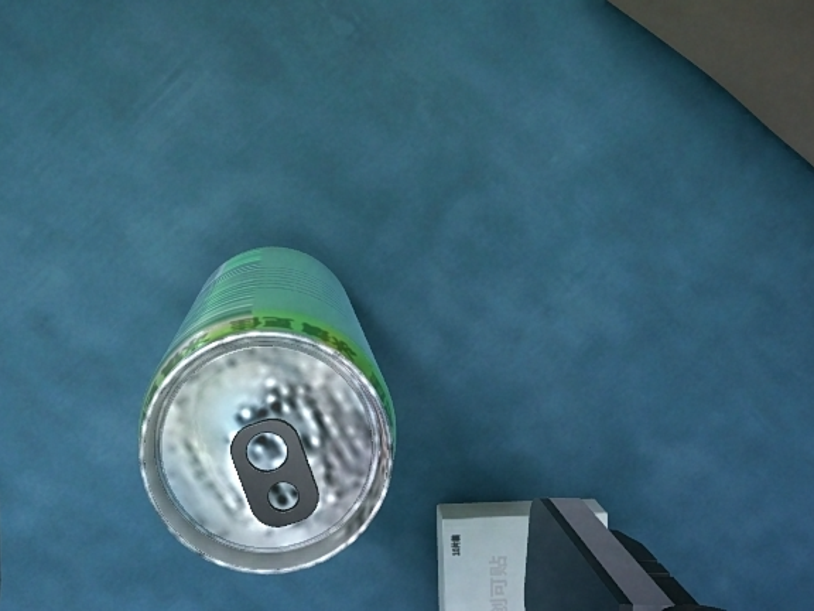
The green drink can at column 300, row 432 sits 4.4 centimetres from the gripper's fingertips.
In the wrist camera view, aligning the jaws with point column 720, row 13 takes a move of 12.5 centimetres to the right and 10.1 centimetres up.
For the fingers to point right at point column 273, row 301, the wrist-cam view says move up.
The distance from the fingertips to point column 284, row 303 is 6.7 centimetres.
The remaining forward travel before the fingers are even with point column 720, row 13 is 11.7 centimetres.
